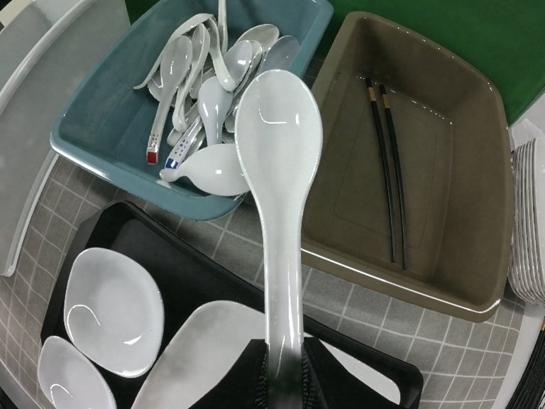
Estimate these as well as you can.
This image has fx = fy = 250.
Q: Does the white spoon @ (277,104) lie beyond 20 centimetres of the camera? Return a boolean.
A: False
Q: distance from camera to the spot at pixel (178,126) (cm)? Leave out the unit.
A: 23
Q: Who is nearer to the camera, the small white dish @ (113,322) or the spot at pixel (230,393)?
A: spot at pixel (230,393)
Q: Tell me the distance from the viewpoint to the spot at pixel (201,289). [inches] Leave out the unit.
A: 9
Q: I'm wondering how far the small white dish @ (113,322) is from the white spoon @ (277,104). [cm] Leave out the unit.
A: 26
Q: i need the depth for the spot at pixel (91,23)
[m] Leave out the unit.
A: 0.20
